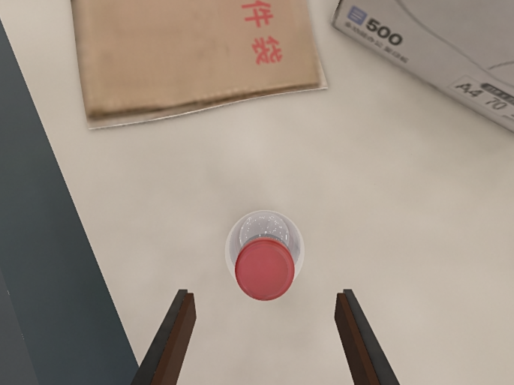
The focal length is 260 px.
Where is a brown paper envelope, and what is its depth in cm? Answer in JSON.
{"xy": [242, 40], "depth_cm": 38.3}
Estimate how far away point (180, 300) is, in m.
0.109
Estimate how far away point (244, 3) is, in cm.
38.9
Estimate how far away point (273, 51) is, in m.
0.382
